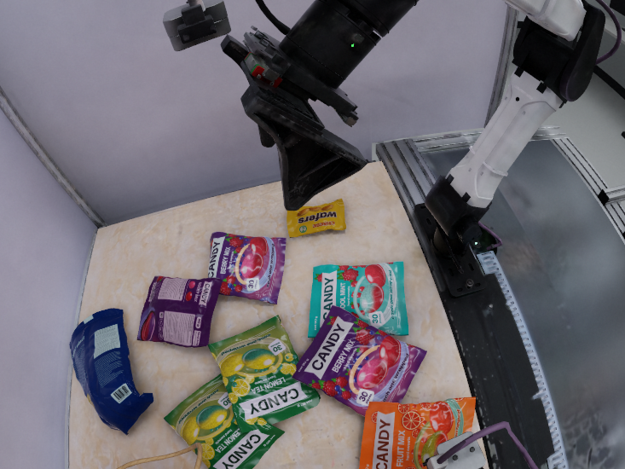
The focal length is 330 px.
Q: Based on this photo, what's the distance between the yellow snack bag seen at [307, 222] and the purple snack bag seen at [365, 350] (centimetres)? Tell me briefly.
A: Best guess: 27.2 cm.
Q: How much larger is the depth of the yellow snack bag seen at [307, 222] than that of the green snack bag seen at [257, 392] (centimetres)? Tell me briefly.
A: Close to 18.8 cm.
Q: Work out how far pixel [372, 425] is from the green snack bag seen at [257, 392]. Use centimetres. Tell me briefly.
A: Around 17.2 cm.
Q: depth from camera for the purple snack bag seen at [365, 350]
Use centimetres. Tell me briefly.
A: Around 44.7 cm.
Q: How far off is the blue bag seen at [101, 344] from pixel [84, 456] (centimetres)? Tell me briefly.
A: Best guess: 22.2 cm.
